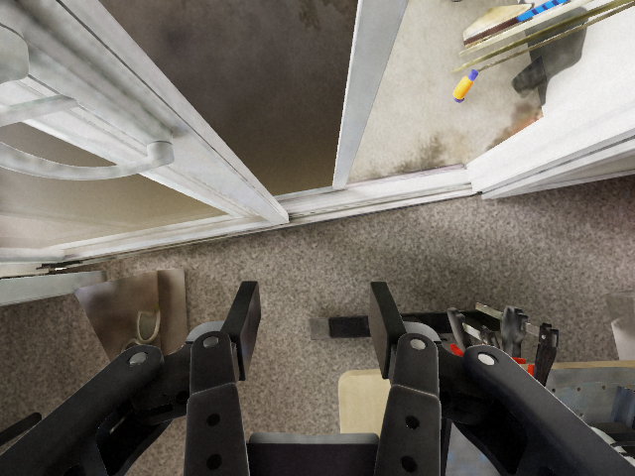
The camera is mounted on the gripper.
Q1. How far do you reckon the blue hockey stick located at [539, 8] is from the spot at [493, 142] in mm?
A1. 471

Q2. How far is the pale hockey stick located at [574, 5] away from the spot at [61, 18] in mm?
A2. 1253

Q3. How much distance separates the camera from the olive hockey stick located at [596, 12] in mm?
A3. 783

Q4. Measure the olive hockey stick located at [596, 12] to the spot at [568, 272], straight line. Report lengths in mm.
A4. 871

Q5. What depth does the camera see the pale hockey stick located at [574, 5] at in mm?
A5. 855

